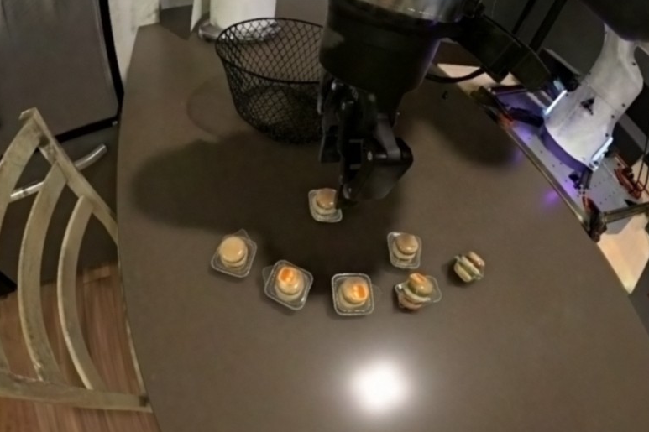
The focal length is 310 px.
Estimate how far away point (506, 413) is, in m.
0.251
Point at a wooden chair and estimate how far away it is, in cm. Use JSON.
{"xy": [14, 167], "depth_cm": 24.6}
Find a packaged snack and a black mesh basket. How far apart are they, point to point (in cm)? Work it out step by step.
Packaged snack: at (325, 211), depth ≈ 30.8 cm
Black mesh basket: at (238, 67), depth ≈ 28.2 cm
Gap in the image plane ≈ 17.8 cm
Depth gap = 30.8 − 28.2 = 2.6 cm
Total distance = √(gap in the image plane² + depth gap²) = √(17.8² + 2.6²) = 18.0 cm
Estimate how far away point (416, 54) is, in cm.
16.0
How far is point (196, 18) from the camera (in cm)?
46.8
